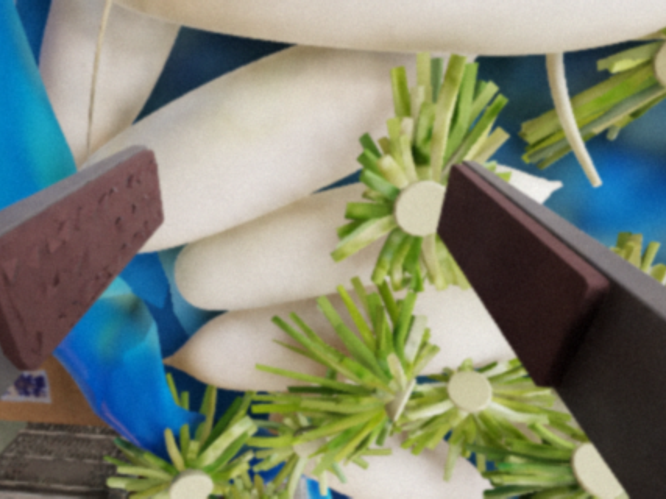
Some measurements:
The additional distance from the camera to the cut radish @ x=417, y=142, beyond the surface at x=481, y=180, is 5.2 centimeters.
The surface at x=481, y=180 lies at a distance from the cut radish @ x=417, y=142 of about 5.7 centimeters.
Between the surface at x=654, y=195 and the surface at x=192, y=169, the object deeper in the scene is the surface at x=654, y=195.
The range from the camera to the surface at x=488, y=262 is 7.4 centimeters.
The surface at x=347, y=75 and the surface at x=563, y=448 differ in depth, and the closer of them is the surface at x=347, y=75.
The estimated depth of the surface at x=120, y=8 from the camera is 15.9 centimeters.
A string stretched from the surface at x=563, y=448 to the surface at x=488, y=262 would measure 16.7 centimeters.
